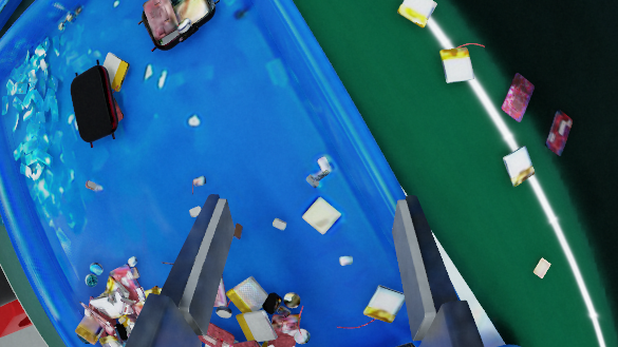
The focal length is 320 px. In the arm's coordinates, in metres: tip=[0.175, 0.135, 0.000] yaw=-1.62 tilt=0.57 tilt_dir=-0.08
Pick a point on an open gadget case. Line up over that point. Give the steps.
Open gadget case: pixel (166, 31)
Where the gripper would land: (315, 198)
Error right in the image ~ -0.086 m
Error up in the image ~ 0.093 m
Image right, in the arm's axes = (cos(yaw), sin(yaw)) = (cos(-1.62), sin(-1.62)) = (-0.049, -0.999)
Image up, in the arm's axes = (-sin(yaw), cos(yaw)) = (0.999, -0.049)
Move = error right * image right + error up * image up = -0.086 * (-0.049, -0.999) + 0.093 * (0.999, -0.049) = (0.097, 0.081) m
Target = tip + move = (0.175, 0.135) + (0.097, 0.081) = (0.272, 0.216) m
Length of the move = sqrt(0.097**2 + 0.081**2) = 0.126 m
Lined up before the move (within 0.02 m)? 0.126 >= 0.02, so no
